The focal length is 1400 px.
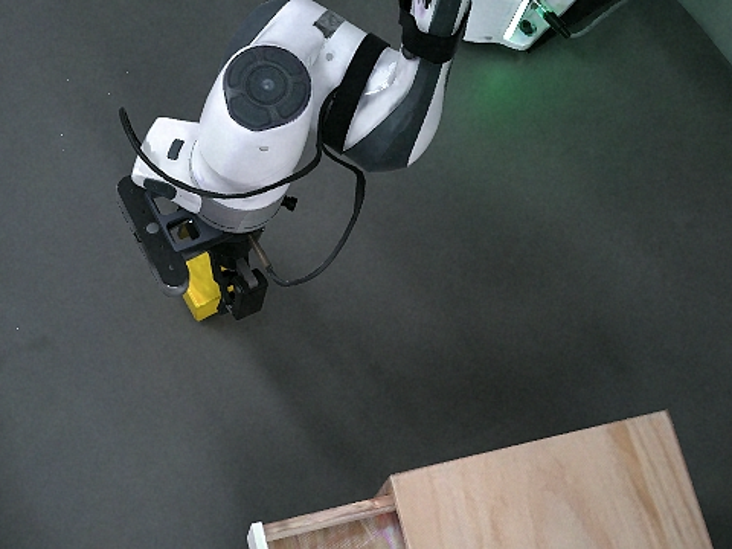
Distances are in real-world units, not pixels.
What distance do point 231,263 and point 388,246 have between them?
0.26 meters

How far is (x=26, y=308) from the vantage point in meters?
1.43

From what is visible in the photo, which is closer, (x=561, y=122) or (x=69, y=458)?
(x=69, y=458)

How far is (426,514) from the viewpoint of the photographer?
1206 mm

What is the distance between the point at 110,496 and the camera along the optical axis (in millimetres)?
1380

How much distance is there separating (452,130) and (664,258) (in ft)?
0.89

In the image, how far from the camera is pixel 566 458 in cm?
123.7

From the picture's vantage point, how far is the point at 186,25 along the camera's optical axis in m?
1.55

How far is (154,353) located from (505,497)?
415 millimetres

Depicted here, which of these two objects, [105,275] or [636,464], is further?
[105,275]

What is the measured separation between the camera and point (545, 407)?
146.1 centimetres

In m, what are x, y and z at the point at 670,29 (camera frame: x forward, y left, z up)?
(1.623, -0.353, 0.284)

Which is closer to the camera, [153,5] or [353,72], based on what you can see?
[353,72]

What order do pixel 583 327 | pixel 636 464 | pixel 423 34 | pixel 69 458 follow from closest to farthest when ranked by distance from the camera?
pixel 423 34
pixel 636 464
pixel 69 458
pixel 583 327

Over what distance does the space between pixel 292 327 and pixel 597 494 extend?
0.39m

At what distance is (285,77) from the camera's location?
1084mm

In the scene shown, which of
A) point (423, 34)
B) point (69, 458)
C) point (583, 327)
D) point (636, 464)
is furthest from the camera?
point (583, 327)

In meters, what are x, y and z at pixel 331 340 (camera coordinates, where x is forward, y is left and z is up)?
(1.457, 0.036, -0.069)

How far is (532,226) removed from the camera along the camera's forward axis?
152.4cm

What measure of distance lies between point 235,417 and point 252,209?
318 mm

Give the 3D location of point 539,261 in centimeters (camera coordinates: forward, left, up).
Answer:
(151.2, -18.7, 1.4)

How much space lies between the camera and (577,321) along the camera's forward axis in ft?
4.91

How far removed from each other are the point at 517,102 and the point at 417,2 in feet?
1.71
